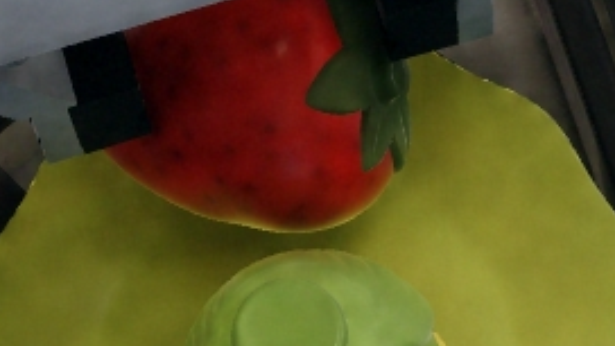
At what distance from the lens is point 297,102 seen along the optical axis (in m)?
0.358

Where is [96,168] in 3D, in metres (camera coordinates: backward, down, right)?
(-0.402, -0.001, -0.031)

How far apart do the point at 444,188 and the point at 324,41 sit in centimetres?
4.4

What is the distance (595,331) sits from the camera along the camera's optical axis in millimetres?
384

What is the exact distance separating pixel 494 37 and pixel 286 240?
5.7 cm

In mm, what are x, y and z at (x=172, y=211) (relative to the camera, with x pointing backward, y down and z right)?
(-401, 6, -19)

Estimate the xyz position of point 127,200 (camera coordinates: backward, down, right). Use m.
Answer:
(-0.401, 0.004, -0.026)

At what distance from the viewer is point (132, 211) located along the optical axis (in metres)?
0.401

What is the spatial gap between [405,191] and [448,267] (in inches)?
0.52

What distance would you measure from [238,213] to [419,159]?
3.9 centimetres

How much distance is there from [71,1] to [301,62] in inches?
2.16

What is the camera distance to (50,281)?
1.306 ft

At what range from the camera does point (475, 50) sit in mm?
433

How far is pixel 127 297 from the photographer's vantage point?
1.307ft

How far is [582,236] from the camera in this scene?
1.273 feet

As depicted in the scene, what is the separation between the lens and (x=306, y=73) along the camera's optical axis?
0.358 meters

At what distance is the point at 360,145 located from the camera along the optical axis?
0.365 metres
